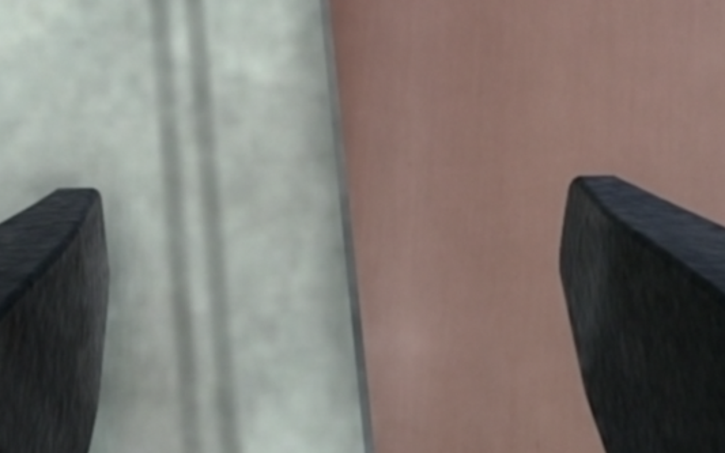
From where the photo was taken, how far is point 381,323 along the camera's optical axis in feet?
0.694

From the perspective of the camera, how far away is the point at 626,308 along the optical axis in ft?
0.304

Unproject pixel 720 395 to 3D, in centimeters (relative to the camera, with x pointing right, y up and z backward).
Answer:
(2.4, -1.2, -7.8)

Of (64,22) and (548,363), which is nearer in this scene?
(64,22)

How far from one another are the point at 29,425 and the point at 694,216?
0.056 metres

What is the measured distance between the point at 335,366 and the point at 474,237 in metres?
0.102

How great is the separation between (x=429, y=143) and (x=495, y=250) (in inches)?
0.96

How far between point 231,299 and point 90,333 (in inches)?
0.93

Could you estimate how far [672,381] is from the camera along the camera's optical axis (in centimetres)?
8.5

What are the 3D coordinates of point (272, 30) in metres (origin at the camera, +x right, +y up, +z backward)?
(-0.010, 0.022, -0.125)

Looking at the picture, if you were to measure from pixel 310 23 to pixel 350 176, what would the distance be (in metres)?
0.093

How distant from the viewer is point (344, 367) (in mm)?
118

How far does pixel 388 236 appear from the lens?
0.706ft

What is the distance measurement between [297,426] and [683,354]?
0.151 feet

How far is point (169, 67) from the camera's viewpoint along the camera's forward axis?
0.406 ft

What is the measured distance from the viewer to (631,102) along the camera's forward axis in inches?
8.79

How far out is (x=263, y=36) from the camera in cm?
12.5

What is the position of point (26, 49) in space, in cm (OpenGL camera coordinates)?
(-3.7, 1.9, -12.3)

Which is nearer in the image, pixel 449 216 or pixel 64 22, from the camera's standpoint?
pixel 64 22

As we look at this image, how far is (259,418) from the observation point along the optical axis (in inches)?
4.56
